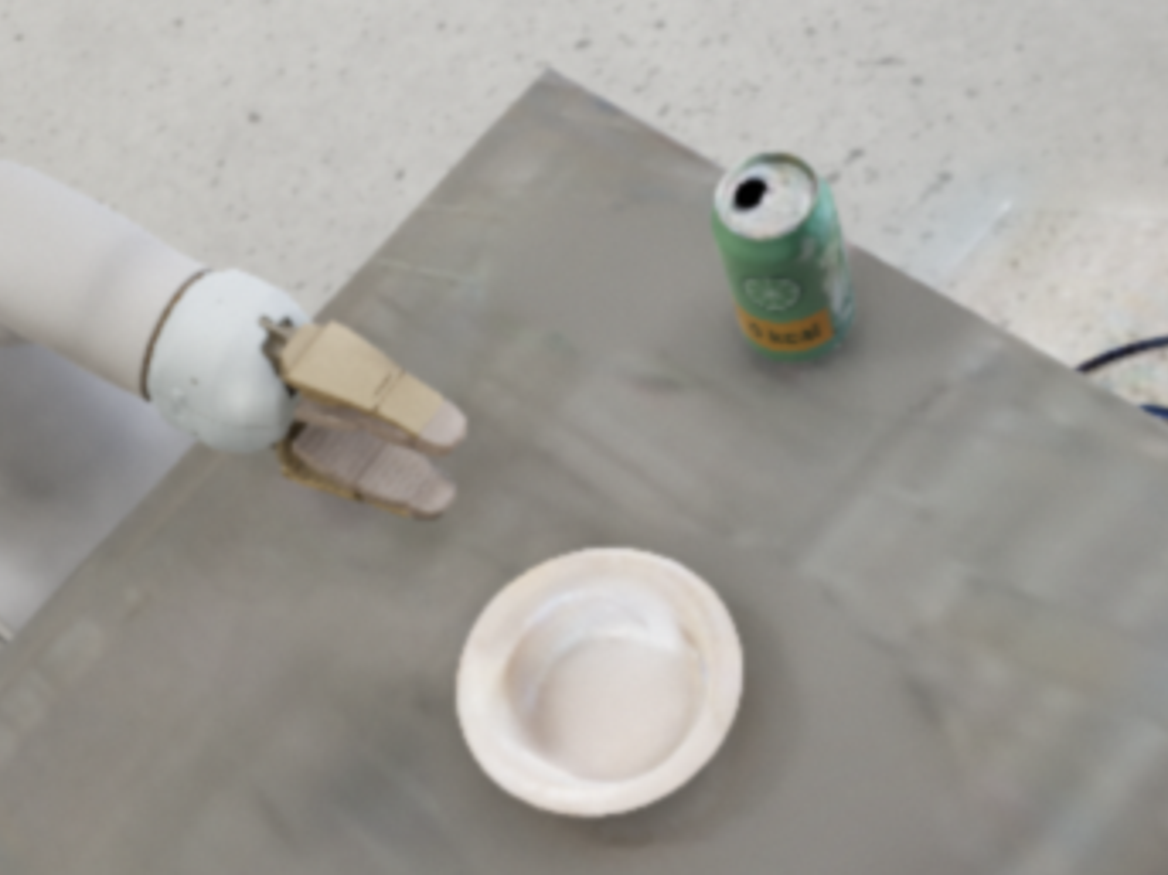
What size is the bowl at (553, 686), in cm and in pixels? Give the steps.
Real size ≈ 15.2 cm
Edges: (457, 682), (742, 682)
Apparent size = 742 - 457 = 285 px
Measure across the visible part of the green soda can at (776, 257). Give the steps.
Real size ≈ 6.4 cm
Edges: (725, 271), (843, 241)
Apparent size = √((843 - 725)² + (271 - 241)²) = 122 px
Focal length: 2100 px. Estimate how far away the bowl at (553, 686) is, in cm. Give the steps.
Distance = focal length · real size / apparent size = 2100 · 15.2 / 285 = 112.0 cm
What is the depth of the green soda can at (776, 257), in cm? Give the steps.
Distance = focal length · real size / apparent size = 2100 · 6.4 / 122 = 110.2 cm
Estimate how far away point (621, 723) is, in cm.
112.6
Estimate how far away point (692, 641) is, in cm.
110.8
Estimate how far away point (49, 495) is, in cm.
196.0
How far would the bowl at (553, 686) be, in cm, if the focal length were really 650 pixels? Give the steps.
Distance = focal length · real size / apparent size = 650 · 15.2 / 285 = 34.7 cm
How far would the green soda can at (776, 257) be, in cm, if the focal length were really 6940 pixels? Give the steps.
Distance = focal length · real size / apparent size = 6940 · 6.4 / 122 = 364.1 cm
